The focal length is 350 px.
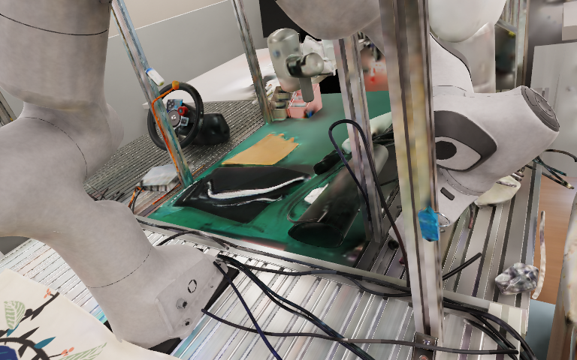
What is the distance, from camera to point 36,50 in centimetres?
33.2

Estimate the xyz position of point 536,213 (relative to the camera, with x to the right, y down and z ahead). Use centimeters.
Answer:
(48.0, 6.5, 68.1)

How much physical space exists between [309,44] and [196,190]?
105.2cm

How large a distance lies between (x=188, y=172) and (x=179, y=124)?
0.277 meters

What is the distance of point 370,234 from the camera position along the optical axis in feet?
2.341

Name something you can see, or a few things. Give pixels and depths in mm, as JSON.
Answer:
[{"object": "tan sheet", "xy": [261, 151], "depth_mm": 1226}, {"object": "steering wheel", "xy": [197, 124], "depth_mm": 1268}, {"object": "black striped fabric", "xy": [239, 191], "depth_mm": 1003}]

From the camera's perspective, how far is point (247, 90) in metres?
2.026

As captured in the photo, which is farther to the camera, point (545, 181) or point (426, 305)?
point (545, 181)

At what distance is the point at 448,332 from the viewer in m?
0.480

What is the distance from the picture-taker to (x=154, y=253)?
57.0 cm

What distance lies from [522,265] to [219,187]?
78.5 cm

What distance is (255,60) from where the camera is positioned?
4.415ft

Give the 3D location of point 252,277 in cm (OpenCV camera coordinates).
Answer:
(-6.7, 18.1, 64.6)

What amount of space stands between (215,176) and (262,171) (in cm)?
16.8

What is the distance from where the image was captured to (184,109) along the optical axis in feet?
4.211

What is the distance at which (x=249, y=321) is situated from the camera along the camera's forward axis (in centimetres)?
57.8

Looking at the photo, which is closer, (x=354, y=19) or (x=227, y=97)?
(x=354, y=19)
